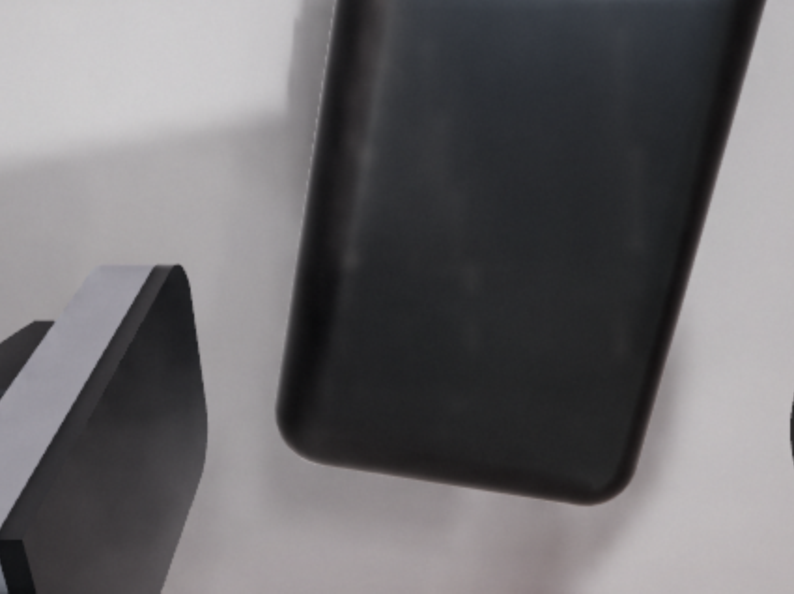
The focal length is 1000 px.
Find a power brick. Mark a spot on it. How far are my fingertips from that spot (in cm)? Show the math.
Where the fingertips would meet: pixel (502, 370), depth ≈ 9.0 cm
Power brick: pixel (497, 182), depth ≈ 9.3 cm
Ahead = object depth − fingertip depth = 9.3 − 9.0 = 0.3 cm
Right of the fingertips ≈ 0.0 cm
Down from the fingertips ≈ -1.7 cm
Distance = √(ahead² + right² + down²) = √(0.3² + 0.0² + (-1.7)²) = 1.7 cm
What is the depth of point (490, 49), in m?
0.089
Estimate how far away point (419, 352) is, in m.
0.098
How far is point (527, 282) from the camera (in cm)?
9.6
